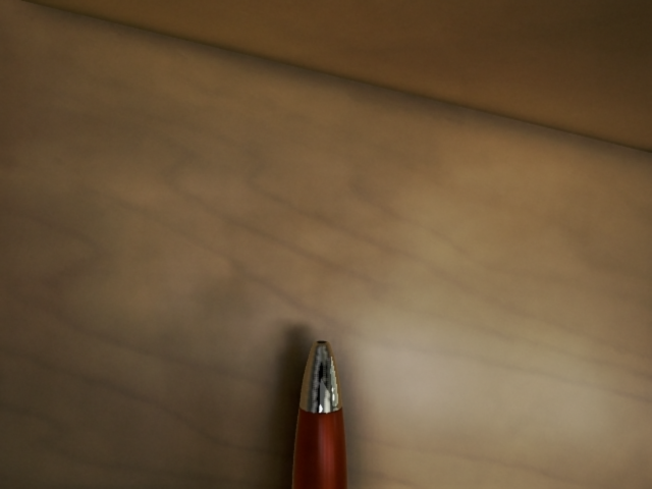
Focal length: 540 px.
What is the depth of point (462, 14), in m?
0.089
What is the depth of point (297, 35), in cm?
11.2
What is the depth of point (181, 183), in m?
0.131
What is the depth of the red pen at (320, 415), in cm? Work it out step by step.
Real size ≈ 1.0 cm
Opposite edges: (298, 415), (343, 415)
Size in pixels = 343 - 298 = 45 px
Distance = focal length * real size / size in pixels = 540 * 1.0 / 45 = 12.0 cm
